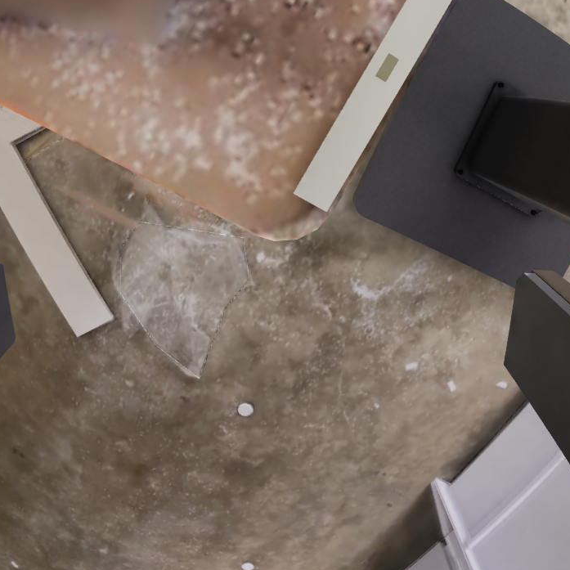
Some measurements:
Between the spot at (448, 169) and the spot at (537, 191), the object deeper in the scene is the spot at (448, 169).
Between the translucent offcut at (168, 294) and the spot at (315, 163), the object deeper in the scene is the translucent offcut at (168, 294).
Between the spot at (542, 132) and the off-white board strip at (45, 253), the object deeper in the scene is the off-white board strip at (45, 253).
